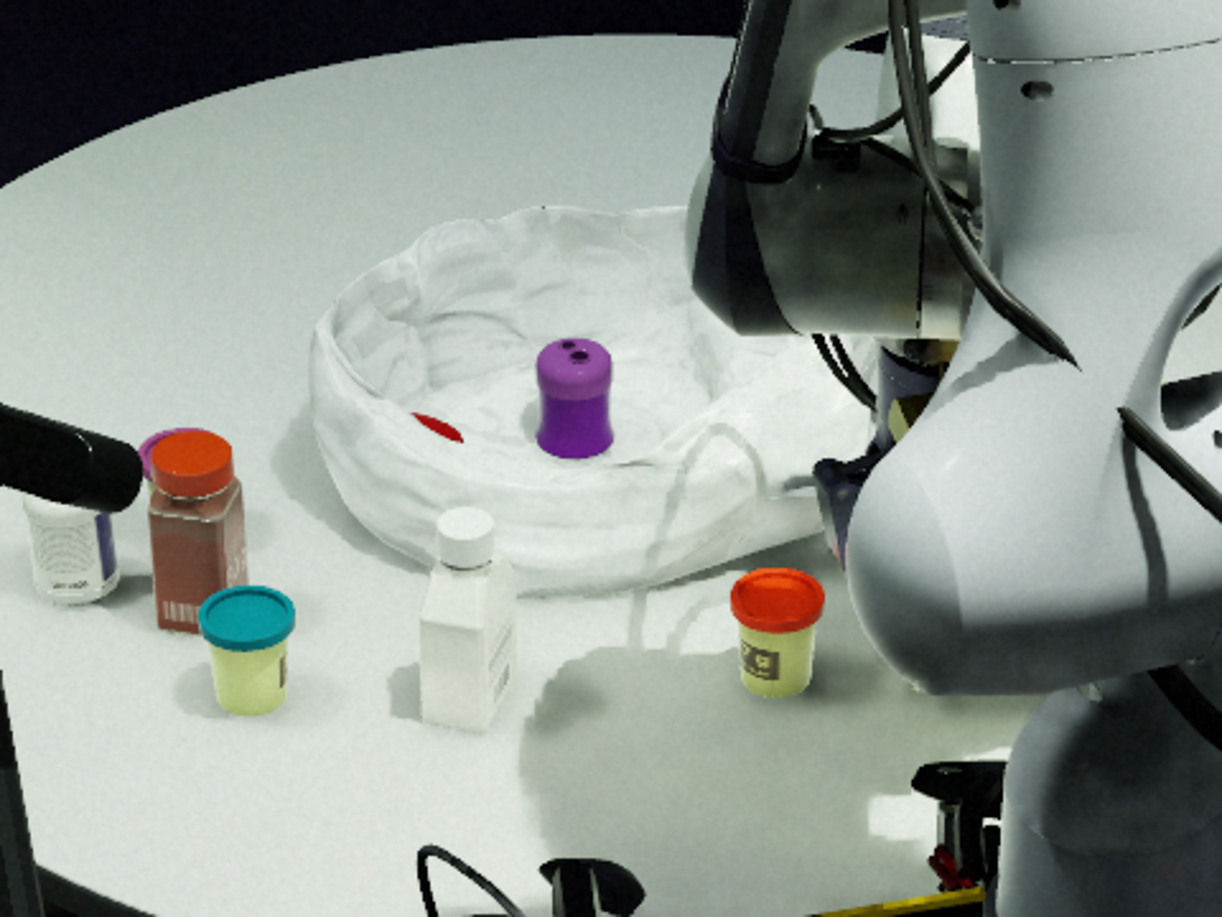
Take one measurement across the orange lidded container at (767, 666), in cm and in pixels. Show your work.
True size: about 3.8 cm
Opposite edges: (741, 659), (812, 659)
Size in pixels = 812 - 741 = 71 px
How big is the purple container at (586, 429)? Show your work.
True size: about 6.9 cm
Opposite edges: (575, 339), (575, 457)
Size in pixels = 457 - 339 = 118 px
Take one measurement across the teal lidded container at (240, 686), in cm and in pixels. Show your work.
True size: about 3.9 cm
Opposite edges: (213, 681), (287, 676)
Size in pixels = sqrt((287 - 213)^2 + (681 - 676)^2) = 74 px
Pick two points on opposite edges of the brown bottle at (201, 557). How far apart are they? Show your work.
True size: about 5.4 cm
Opposite edges: (150, 562), (246, 554)
Size in pixels = sqrt((246 - 150)^2 + (562 - 554)^2) = 96 px
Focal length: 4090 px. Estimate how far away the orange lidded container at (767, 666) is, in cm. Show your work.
Distance from the camera = focal length * true size / size in pixels = 4090 * 3.8 / 71 = 218.9 cm
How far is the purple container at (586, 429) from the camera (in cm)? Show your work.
Distance from the camera = focal length * true size / size in pixels = 4090 * 6.9 / 118 = 239.2 cm
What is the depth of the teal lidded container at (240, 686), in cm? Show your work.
Distance from the camera = focal length * true size / size in pixels = 4090 * 3.9 / 74 = 215.6 cm
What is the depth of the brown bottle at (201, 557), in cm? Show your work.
Distance from the camera = focal length * true size / size in pixels = 4090 * 5.4 / 96 = 230.1 cm
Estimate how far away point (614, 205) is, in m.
2.626
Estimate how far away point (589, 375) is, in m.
2.346
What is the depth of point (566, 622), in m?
2.245
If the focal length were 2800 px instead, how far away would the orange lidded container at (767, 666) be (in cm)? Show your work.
Distance from the camera = focal length * true size / size in pixels = 2800 * 3.8 / 71 = 149.9 cm
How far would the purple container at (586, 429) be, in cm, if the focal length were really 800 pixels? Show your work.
Distance from the camera = focal length * true size / size in pixels = 800 * 6.9 / 118 = 46.8 cm
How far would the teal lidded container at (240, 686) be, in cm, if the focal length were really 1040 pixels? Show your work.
Distance from the camera = focal length * true size / size in pixels = 1040 * 3.9 / 74 = 54.8 cm
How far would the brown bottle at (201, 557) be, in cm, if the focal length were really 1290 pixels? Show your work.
Distance from the camera = focal length * true size / size in pixels = 1290 * 5.4 / 96 = 72.6 cm
